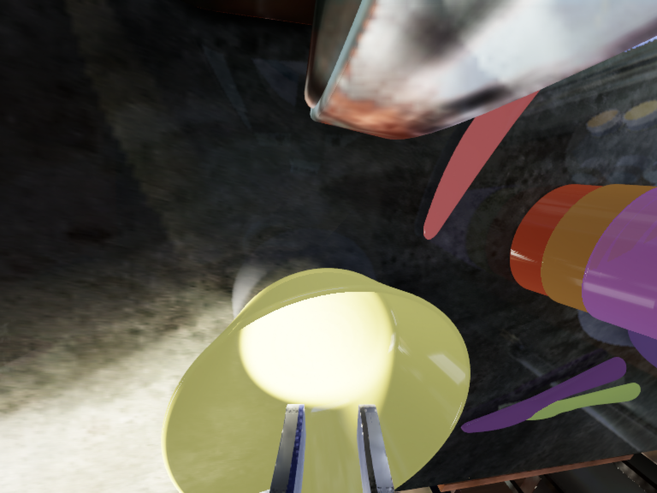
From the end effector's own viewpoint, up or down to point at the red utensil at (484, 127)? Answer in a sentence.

As shown by the wrist cam, the gripper reaches the red utensil at (484, 127) in aim by moving up.

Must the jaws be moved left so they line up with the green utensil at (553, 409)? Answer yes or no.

No

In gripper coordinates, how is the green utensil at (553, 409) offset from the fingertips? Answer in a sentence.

In the end effector's own frame, reaching the green utensil at (553, 409) takes a move of 21.8 cm right, 11.2 cm down and 8.4 cm forward.

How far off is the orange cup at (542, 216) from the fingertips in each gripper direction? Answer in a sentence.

In the tool frame, the orange cup at (542, 216) is offset from the fingertips by 12.8 cm right, 7.9 cm up and 6.0 cm forward.

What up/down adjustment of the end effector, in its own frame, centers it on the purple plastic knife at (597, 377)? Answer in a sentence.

The TCP, moving up or down in the tool frame to center on the purple plastic knife at (597, 377), needs to go 7.3 cm down.

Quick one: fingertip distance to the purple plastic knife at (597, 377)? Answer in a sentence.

From the fingertips, the distance to the purple plastic knife comes to 27.1 cm.

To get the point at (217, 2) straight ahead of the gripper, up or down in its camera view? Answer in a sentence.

Judging by the wrist camera, the tool tip reaches alignment with the point at (217, 2) by moving up.

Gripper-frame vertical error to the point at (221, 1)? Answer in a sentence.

In the eye-in-hand camera, the up/down gap between the gripper's aim and the point at (221, 1) is 15.7 cm up.

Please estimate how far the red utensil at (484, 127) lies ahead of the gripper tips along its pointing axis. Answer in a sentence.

Only counting the approach direction, the red utensil at (484, 127) is forward of the fingertip plane by 5.3 cm.

